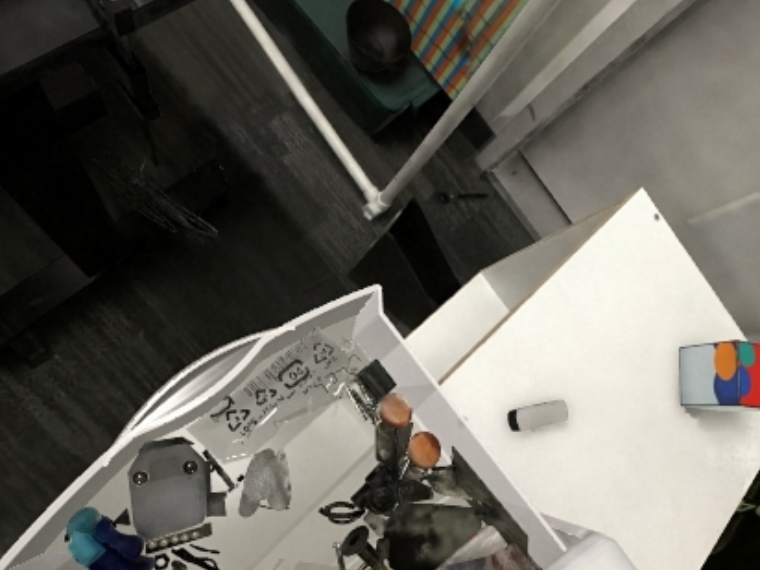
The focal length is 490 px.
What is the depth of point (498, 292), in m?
0.757
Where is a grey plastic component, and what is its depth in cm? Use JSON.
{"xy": [174, 480], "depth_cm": 19.5}
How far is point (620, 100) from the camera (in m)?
1.125
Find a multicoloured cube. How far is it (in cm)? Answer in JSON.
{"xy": [759, 384], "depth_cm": 42.3}
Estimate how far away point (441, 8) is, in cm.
103.4
